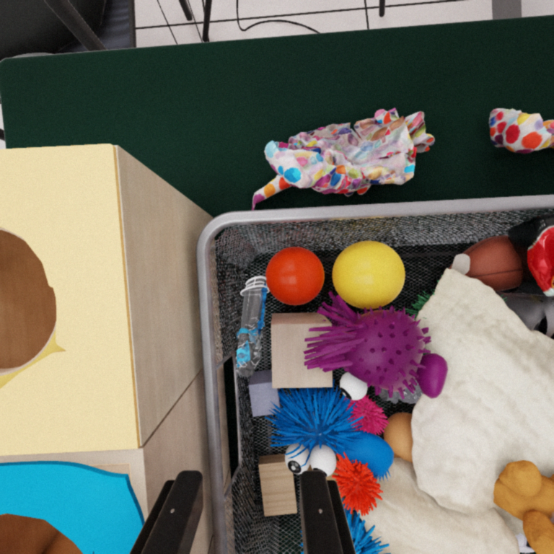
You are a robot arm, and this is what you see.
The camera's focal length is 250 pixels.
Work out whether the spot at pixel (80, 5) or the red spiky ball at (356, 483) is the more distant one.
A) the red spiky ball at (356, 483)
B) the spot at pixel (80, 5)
B
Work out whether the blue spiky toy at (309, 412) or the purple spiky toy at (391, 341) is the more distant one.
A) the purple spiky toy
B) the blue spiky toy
B
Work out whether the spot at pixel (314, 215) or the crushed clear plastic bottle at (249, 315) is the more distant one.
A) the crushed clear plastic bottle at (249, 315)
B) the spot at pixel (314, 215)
A
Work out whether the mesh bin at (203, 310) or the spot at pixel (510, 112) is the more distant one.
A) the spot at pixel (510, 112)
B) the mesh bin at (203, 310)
A
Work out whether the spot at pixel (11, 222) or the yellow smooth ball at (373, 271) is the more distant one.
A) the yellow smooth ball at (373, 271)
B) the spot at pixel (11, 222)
A
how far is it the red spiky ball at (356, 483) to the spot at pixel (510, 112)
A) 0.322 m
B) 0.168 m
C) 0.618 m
A
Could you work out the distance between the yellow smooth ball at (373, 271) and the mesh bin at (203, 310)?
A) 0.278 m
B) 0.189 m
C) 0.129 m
C
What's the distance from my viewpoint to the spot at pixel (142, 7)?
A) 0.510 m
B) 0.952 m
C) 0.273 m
B
